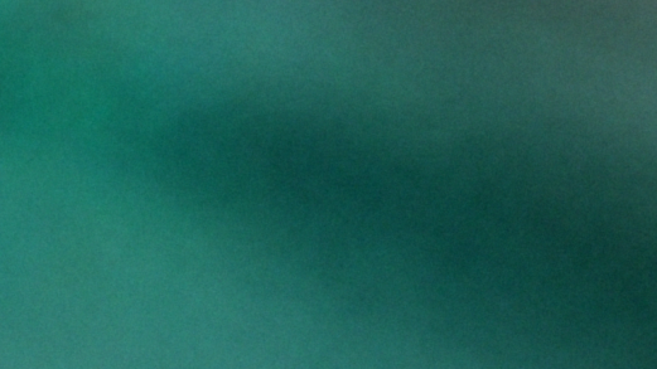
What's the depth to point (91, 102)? 191 mm
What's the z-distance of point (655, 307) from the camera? 173 mm
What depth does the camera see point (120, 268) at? 176 mm
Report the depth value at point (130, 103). 191 mm
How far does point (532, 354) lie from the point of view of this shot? 169 mm
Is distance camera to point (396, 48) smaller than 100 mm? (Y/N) N
